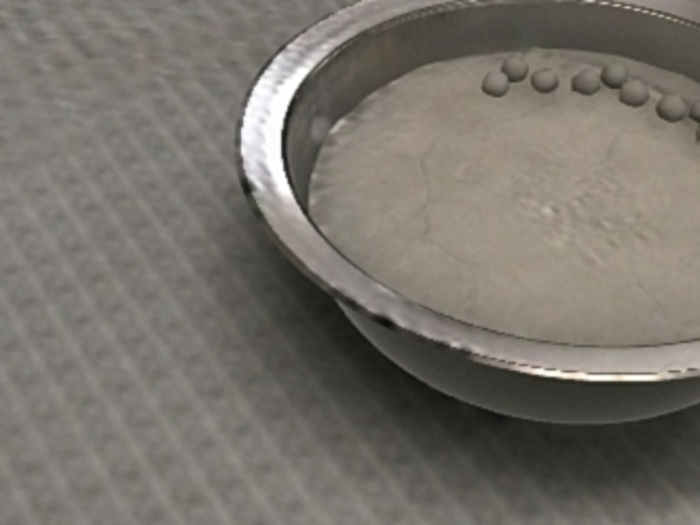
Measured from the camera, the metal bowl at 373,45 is 14.4 in away.
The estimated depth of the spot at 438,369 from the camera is 12.1 in.
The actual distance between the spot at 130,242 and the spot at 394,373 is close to 2.8 in.
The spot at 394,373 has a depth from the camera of 13.2 in.
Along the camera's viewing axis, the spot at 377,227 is 13.1 in out.
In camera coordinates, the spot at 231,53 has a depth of 16.6 in.
